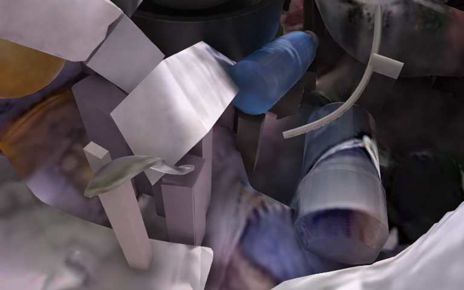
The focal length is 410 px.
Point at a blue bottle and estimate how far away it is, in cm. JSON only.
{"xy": [295, 51], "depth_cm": 26.4}
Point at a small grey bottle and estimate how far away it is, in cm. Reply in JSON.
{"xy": [336, 151], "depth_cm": 24.2}
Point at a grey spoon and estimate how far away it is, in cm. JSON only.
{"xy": [122, 169], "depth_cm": 12.5}
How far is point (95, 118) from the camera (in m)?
0.192
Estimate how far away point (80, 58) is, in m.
0.177
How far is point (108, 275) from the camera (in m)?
0.187
